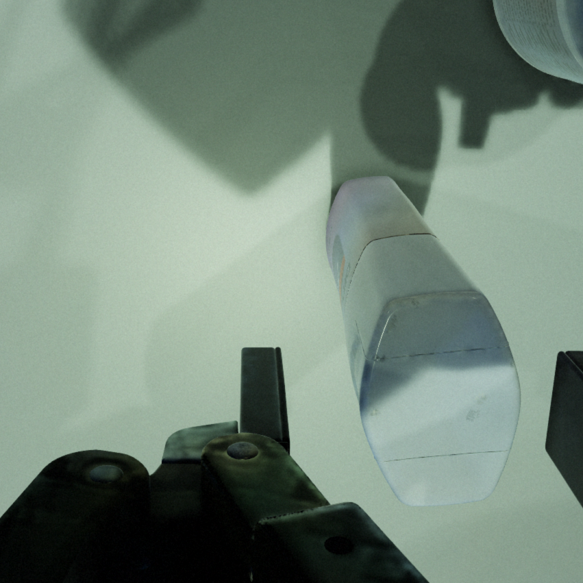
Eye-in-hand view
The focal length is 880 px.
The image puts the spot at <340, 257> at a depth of 23.7 cm.
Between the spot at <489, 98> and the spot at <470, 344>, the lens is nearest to the spot at <470, 344>.
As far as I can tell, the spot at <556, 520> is 31.7 cm from the camera.
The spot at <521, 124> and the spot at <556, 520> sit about 14.1 cm from each other.
